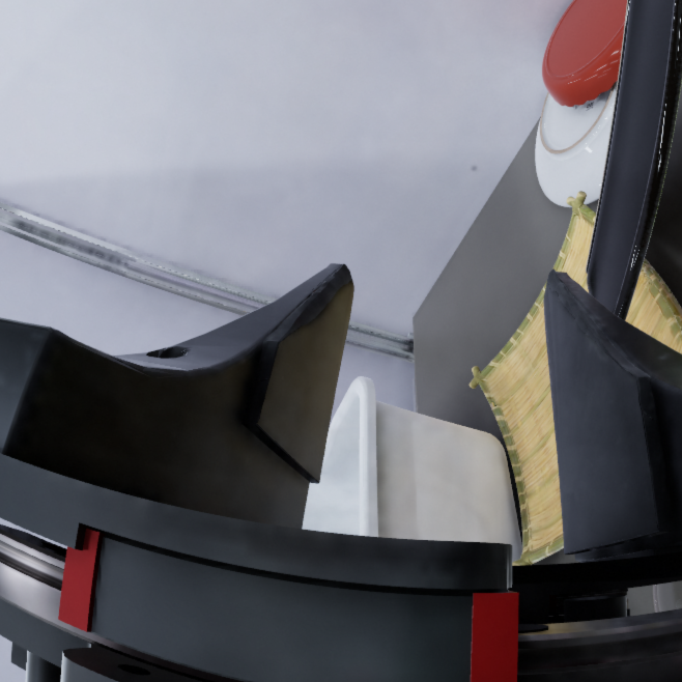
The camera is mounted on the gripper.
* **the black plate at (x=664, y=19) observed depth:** 4.4 inches
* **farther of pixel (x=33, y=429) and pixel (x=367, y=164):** pixel (x=367, y=164)
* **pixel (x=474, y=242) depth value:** 25.1 inches
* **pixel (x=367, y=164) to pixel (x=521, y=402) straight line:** 13.7 inches
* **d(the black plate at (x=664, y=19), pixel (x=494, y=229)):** 18.9 inches
